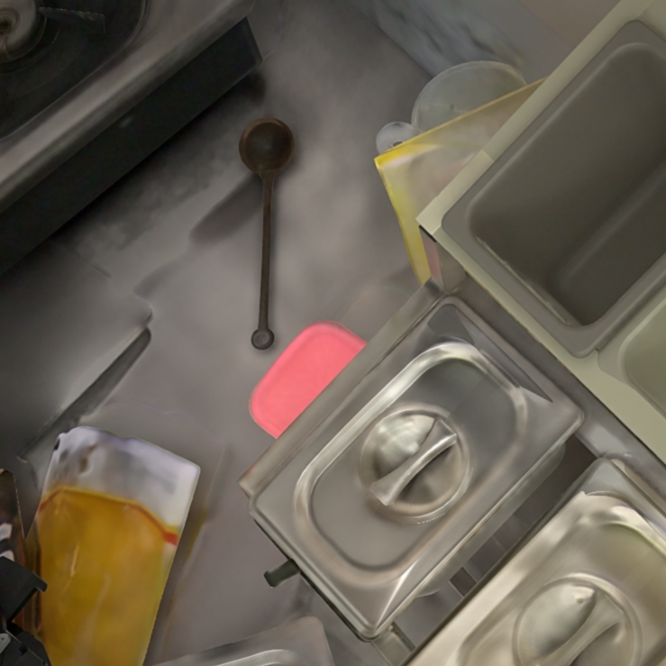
the long handled spoon @ (274, 138) camera distance (cm) ... 121
the steel pan lid @ (429, 454) camera distance (cm) ... 80
the steel food pan @ (445, 317) camera distance (cm) ... 82
the spot at pixel (656, 115) camera distance (cm) ... 82
